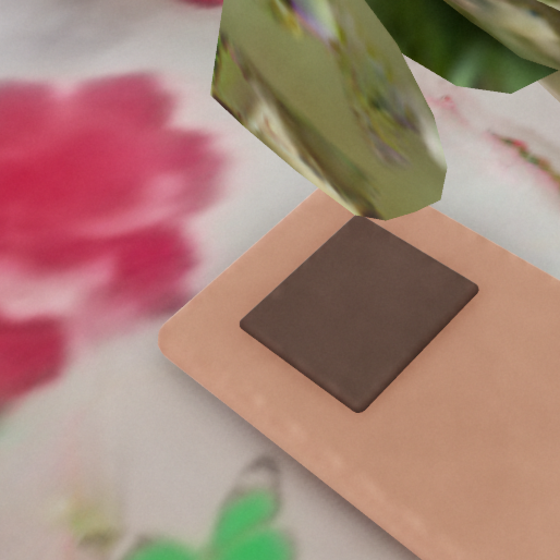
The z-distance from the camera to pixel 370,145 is 11 cm.
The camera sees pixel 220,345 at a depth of 25 cm.
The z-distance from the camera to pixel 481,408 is 23 cm.
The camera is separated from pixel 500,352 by 24 cm.
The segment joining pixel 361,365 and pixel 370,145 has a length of 13 cm.
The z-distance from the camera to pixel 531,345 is 24 cm.
